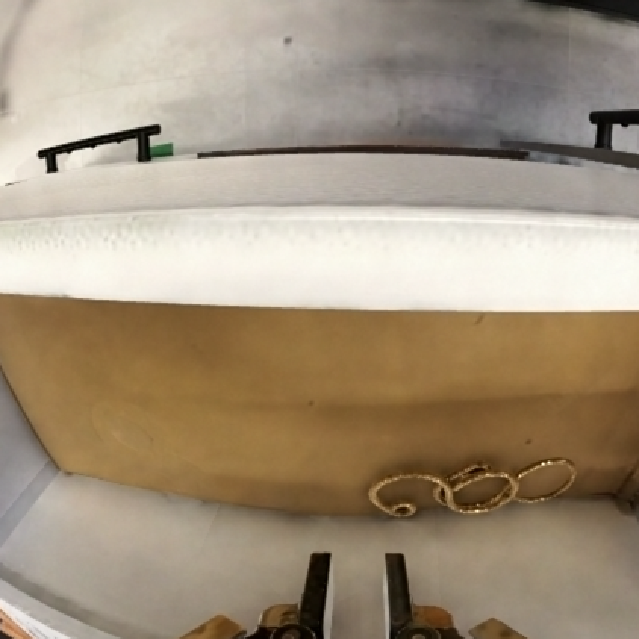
The gripper needs to line up with the gold hook at (x=474, y=476); what side-to-side move does that take? Reply in plain English.
For the gold hook at (x=474, y=476): 50 mm to the right.
What 3D move, in the hand's own frame, puts the fingertips on point (x=0, y=365)? Reply in plain English.
Looks like 179 mm to the left, 60 mm up and 26 mm forward.
What's the forward offset of the gold hook at (x=474, y=476) from the fingertips along the tool axis? Reply in plain English.
40 mm in the pointing direction.
how far do the fingers have to go forward to get to point (x=636, y=553)
Reply in plain English.
About 13 mm, forward only.
Tell me the along-axis distance from the gripper's tips to point (x=112, y=352). Reply in plain English.
Looks like 18 mm.
The gold hook at (x=474, y=476) - up or down from the tool axis in the wrist image? Reply in plain English.
It has to go up to point at the gold hook at (x=474, y=476).
Before approaching point (x=112, y=352), how far must I move horizontally and vertically to be lined up? Reply in plain English.
I'd say 96 mm to the left and 75 mm up.
